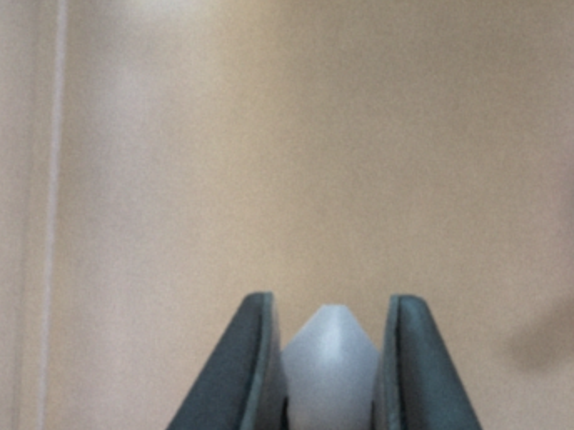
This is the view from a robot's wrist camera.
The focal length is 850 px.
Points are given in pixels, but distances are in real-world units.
Going straight from the spot at 237,344 to the spot at 219,412 covers 1.2 cm.
The estimated distance from the spot at 306,327 to the spot at 347,320 is 0.5 cm.
Along the camera's viewing axis, the spot at 237,344 is 9.1 cm out.
The spot at 396,295 is at a depth of 9.8 cm.
From where the picture was taken, the spot at 347,320 is about 10.4 cm away.
The distance between the lens and the spot at 301,417 is 9.8 cm.
The camera's distance to the spot at 449,405 comes out to 7.9 cm.
Checking the spot at 219,412 against the spot at 306,327, the one with less depth is the spot at 219,412.
